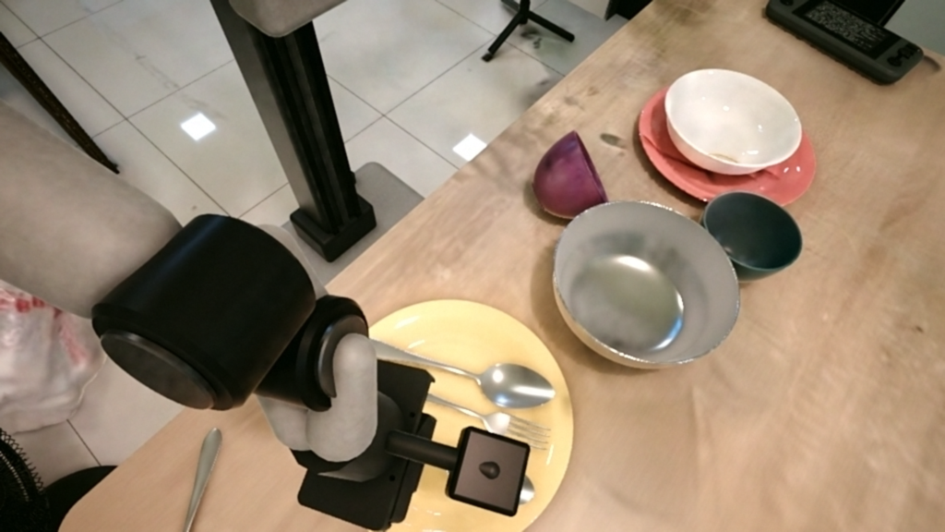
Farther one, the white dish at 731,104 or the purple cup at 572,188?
white dish
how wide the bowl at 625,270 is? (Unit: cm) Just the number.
17.3
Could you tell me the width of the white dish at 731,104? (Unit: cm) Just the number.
16.7
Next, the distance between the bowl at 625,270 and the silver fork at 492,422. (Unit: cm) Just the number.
22.1
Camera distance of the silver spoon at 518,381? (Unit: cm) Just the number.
47.9
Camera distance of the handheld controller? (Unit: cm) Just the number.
71.3
